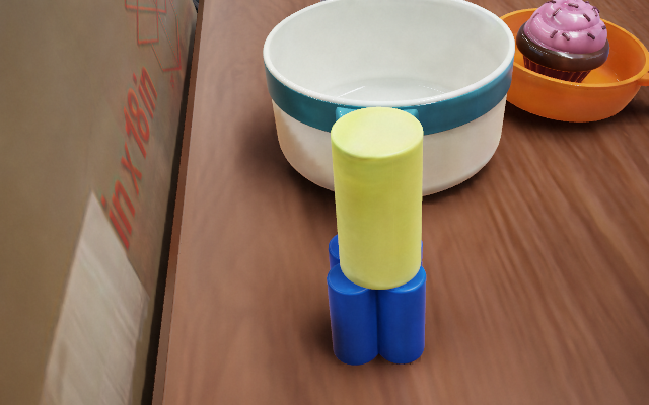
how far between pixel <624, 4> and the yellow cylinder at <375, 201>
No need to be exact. 38 cm.
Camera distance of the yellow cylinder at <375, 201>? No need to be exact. 24 cm.
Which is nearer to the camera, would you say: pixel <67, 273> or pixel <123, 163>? Pixel <67, 273>.
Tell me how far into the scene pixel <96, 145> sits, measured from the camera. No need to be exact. 37 cm.
